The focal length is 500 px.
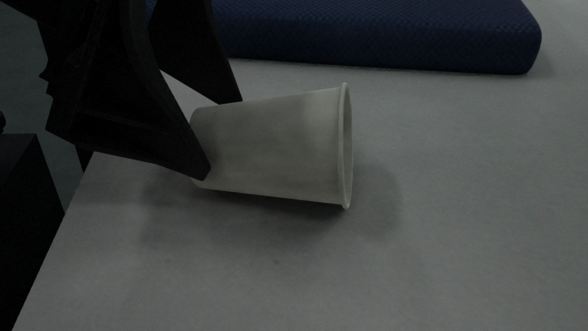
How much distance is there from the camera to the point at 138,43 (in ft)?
0.762

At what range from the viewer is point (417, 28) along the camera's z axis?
0.461m

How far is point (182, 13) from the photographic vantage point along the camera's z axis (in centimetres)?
32.0

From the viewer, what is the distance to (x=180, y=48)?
0.334m

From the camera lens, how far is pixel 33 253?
42.2 cm

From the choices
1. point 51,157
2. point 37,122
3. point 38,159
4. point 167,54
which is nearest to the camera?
point 167,54

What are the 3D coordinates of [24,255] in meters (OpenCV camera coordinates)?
(-0.218, 0.073, 0.407)

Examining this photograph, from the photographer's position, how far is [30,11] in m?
0.262

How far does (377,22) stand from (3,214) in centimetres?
35.0

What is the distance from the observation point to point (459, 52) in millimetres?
466

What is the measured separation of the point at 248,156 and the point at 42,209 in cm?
24.4

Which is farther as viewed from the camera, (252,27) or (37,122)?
(37,122)

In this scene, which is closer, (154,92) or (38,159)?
(154,92)

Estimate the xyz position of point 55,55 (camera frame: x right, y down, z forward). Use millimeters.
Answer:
(-124, -57, 262)

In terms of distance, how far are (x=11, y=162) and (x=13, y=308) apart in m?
0.113

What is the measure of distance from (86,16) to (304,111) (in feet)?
0.418

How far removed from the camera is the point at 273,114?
29.8 centimetres
